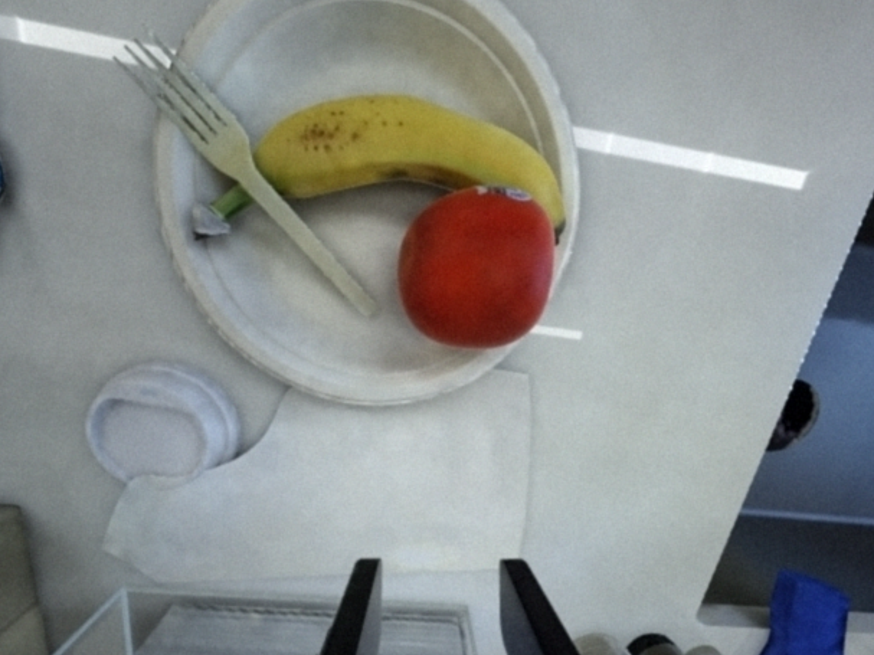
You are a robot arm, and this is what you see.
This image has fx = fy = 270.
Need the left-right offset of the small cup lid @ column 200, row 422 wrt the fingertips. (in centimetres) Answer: Left by 14.3 cm.
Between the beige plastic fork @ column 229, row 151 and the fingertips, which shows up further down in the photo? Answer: The fingertips.
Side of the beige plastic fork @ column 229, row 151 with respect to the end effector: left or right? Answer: Left.
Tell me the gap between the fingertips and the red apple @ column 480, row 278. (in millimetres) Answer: 103 mm.
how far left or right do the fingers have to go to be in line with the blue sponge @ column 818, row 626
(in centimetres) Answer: Right by 34.8 cm.
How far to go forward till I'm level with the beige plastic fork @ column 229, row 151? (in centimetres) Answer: 5.2 cm.
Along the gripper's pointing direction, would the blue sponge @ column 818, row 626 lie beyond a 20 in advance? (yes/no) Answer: No.
